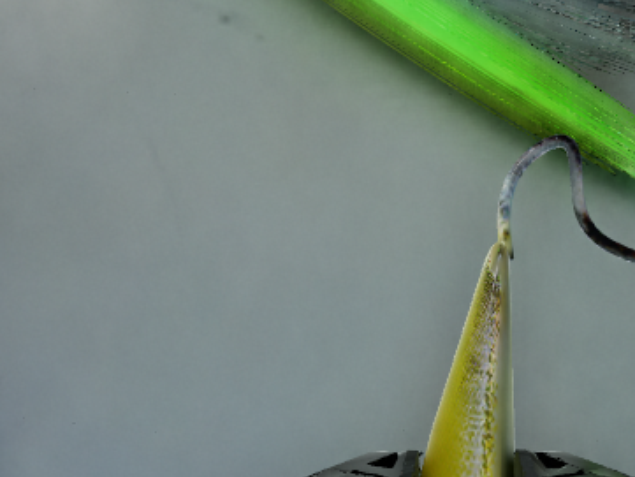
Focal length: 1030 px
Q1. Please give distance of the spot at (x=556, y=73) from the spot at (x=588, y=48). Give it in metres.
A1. 0.010 metres

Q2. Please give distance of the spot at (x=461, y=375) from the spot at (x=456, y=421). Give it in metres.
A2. 0.005 metres

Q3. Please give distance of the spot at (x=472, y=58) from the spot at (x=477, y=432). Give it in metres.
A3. 0.076 metres

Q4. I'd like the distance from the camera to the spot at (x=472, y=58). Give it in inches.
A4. 6.5 inches

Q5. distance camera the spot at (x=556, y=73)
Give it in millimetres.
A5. 163 millimetres

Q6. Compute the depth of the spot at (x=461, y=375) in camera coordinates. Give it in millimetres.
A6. 110 millimetres

